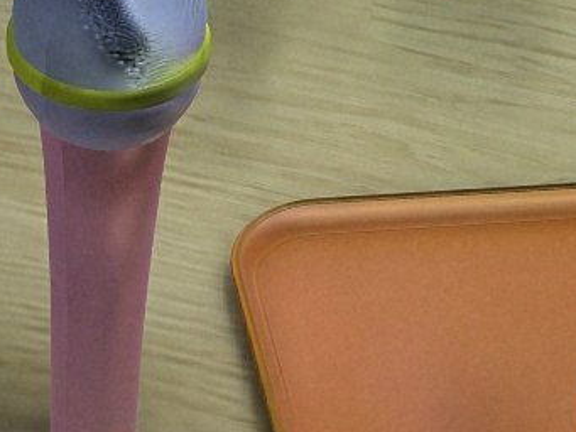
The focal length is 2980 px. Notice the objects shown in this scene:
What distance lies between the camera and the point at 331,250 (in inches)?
36.23

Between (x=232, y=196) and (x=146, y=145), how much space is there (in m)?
0.186

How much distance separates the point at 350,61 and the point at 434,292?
0.398 feet

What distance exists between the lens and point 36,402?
2.827 feet

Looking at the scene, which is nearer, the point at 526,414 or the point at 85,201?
the point at 85,201

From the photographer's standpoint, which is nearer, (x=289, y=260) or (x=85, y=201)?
(x=85, y=201)

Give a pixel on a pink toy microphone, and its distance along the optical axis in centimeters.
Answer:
(112, 115), 73.7 centimeters

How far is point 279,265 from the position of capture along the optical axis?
0.913 metres

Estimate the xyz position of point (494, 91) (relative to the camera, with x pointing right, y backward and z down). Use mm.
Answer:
(69, -994, -41)

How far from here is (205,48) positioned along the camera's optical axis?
0.749 m

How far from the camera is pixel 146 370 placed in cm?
87.6

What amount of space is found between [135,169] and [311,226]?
0.563ft

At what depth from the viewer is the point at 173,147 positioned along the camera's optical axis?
0.957 metres

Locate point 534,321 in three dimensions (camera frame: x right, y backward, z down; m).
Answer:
(0.075, -0.902, 0.032)

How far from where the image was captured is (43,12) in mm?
729

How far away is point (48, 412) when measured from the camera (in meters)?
0.859

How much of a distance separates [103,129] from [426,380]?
177 mm
